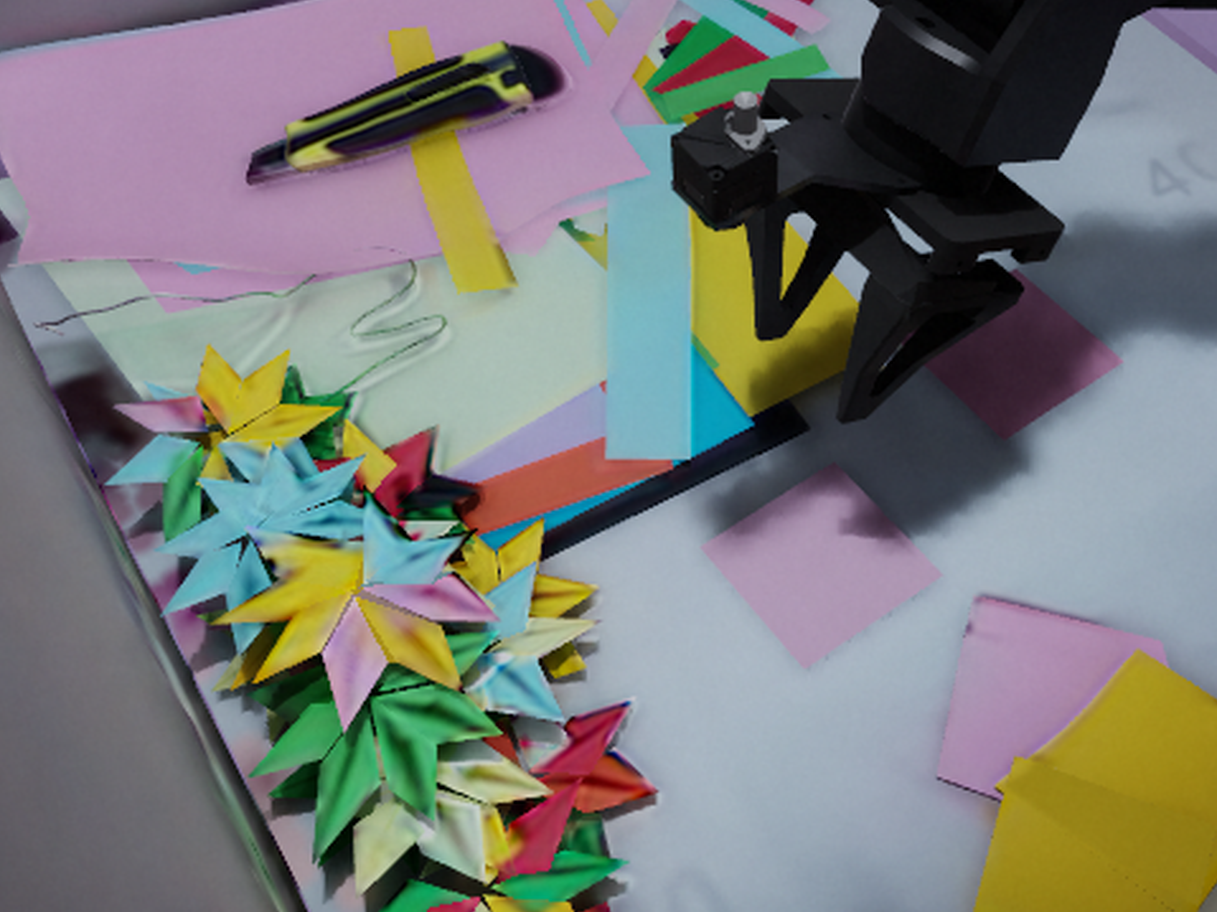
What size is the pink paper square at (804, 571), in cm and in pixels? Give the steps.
True span ~ 7.1 cm
Edges: (752, 608), (886, 516)
Span in the image = sqrt((886 - 752)**2 + (608 - 516)**2) = 163 px
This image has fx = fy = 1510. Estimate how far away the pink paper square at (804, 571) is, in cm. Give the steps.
Depth = focal length * true span / span in the image = 1510 * 7.1 / 163 = 65.8 cm
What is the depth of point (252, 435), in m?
0.63
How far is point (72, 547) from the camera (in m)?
0.52
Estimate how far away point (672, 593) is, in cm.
62.6
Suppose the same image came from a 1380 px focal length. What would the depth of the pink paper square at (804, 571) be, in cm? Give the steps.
Depth = focal length * true span / span in the image = 1380 * 7.1 / 163 = 60.1 cm
